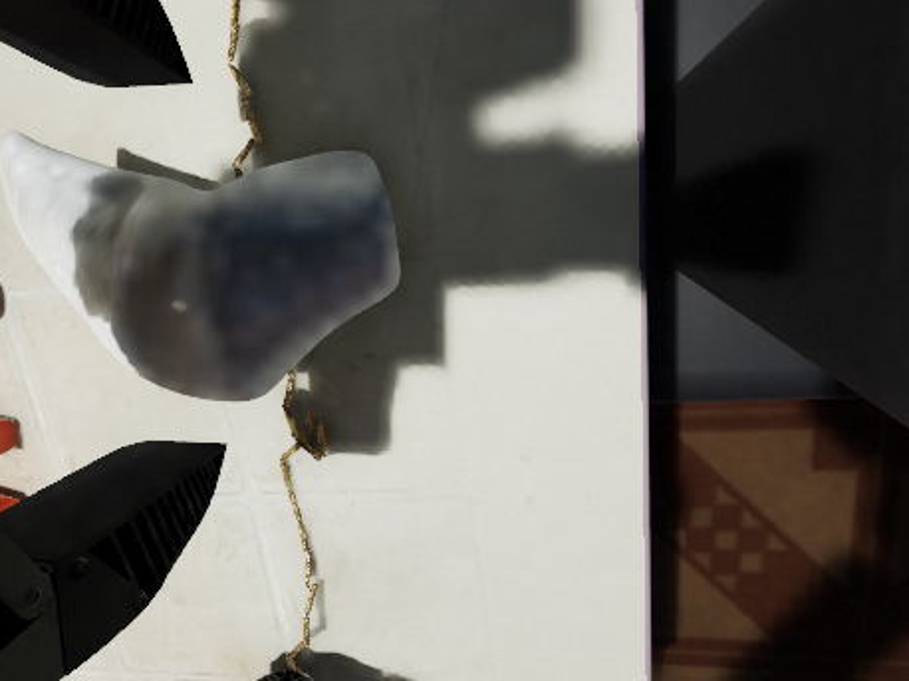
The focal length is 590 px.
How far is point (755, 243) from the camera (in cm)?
29.5
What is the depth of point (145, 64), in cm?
13.5
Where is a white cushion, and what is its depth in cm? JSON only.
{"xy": [114, 239], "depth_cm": 14.8}
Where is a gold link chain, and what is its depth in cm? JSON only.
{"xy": [235, 8], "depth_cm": 19.1}
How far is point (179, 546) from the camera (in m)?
0.140
